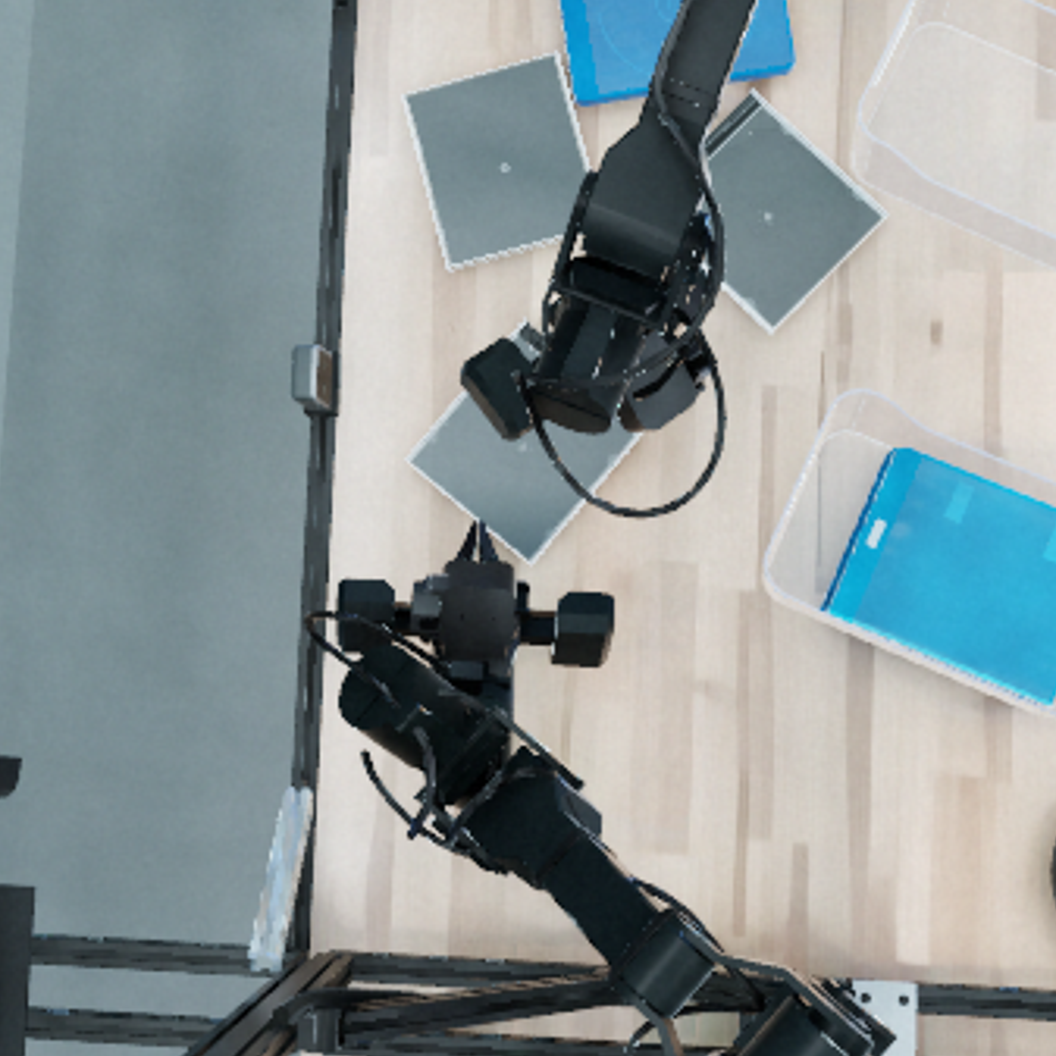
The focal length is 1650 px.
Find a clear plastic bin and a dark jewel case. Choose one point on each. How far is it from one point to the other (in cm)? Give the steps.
Clear plastic bin: at (806, 524), depth ≈ 123.7 cm
Dark jewel case: at (512, 173), depth ≈ 126.9 cm
Difference in the image plane ≈ 34.9 cm
Depth difference = 126.9 - 123.7 = 3.2 cm
Distance = sqrt(difference in the image plane^2 + depth difference^2) = sqrt(34.9^2 + 3.2^2) = 35.0 cm
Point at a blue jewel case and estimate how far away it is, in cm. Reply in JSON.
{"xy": [1035, 584], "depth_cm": 118.7}
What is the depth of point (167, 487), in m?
2.044
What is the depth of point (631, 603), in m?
1.244
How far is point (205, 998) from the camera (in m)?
1.983
